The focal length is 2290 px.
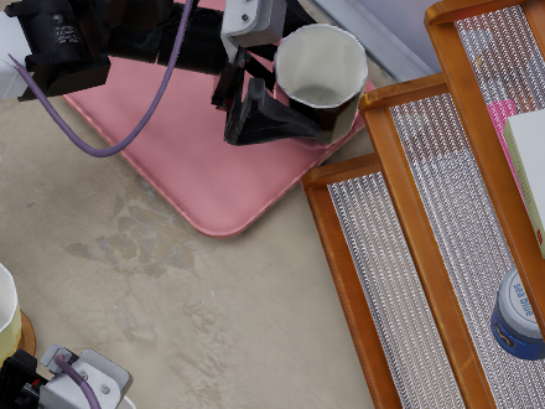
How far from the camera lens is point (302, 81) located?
6.939 feet

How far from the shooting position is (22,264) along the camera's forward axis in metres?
2.064

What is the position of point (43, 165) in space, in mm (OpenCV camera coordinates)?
(-210, -36, 2104)

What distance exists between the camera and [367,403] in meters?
2.022

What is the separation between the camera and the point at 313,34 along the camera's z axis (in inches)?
80.69

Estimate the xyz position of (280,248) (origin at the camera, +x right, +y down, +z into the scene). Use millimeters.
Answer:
(7, 40, 2078)

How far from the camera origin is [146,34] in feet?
6.446

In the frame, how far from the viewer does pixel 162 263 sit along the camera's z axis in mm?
2068

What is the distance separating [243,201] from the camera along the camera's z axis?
209.0 cm

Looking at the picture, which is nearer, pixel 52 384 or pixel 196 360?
pixel 52 384

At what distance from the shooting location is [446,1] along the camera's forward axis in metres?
1.832

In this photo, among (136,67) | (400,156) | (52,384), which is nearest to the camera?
(52,384)

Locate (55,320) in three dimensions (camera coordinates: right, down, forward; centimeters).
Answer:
(-19.4, 10.3, 204.3)

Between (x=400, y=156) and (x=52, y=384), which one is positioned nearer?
(x=52, y=384)

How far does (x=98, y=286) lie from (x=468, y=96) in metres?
0.424

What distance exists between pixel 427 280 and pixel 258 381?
0.695ft

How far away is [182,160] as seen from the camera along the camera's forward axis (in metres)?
2.105

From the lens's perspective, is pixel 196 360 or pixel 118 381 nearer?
pixel 118 381

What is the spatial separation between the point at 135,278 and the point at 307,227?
0.164m

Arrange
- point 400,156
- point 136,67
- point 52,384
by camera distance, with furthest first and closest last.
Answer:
point 136,67 → point 400,156 → point 52,384

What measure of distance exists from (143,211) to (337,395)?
0.811 ft

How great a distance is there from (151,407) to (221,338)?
0.088 m

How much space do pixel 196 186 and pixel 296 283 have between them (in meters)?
0.130
